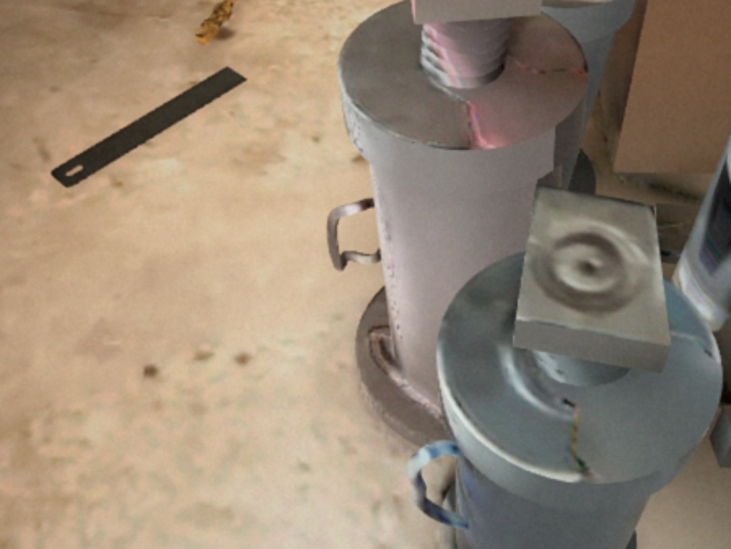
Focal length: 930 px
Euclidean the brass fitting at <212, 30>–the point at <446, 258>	18.7 inches
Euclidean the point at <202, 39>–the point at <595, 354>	25.4 inches
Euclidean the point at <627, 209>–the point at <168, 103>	22.1 inches
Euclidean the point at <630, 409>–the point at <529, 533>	3.7 inches
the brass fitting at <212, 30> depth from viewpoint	34.6 inches
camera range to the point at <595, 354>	12.7 inches
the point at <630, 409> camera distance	13.8 inches
